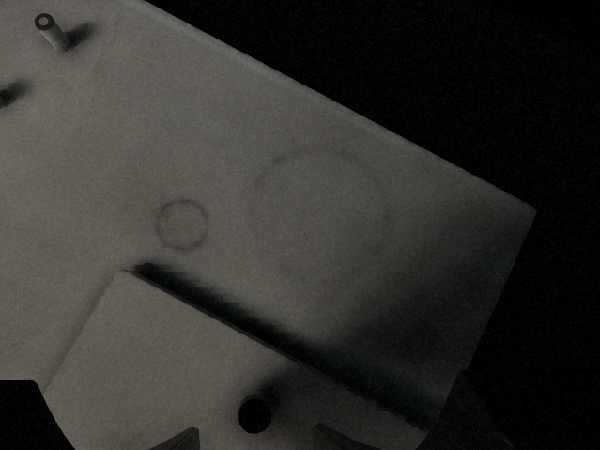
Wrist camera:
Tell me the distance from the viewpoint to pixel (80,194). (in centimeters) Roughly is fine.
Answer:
19cm
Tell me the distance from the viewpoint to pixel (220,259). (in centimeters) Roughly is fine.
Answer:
19cm
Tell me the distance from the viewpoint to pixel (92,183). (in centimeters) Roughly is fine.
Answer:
19cm
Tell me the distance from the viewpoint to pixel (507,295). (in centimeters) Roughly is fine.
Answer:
21cm
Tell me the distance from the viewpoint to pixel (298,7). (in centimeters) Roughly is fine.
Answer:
22cm
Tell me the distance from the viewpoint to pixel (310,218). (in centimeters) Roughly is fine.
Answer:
20cm
